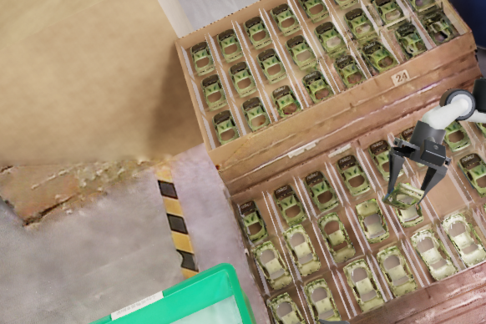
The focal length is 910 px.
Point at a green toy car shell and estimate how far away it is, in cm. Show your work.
Position in the image: (371, 210)
Opposite edges: (360, 225), (384, 217)
Size in pixels = sqrt((384 - 360)**2 + (225 - 217)**2) = 25 px
True size ~ 5.4 cm
Depth = focal length * true size / size in pixels = 910 * 5.4 / 25 = 196.6 cm
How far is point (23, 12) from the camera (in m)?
2.383
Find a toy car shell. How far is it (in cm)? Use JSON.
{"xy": [284, 98], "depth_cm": 213.0}
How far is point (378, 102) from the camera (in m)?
2.098
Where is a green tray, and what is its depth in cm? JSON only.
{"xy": [202, 289], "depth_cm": 162.7}
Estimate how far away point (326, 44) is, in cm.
223.6
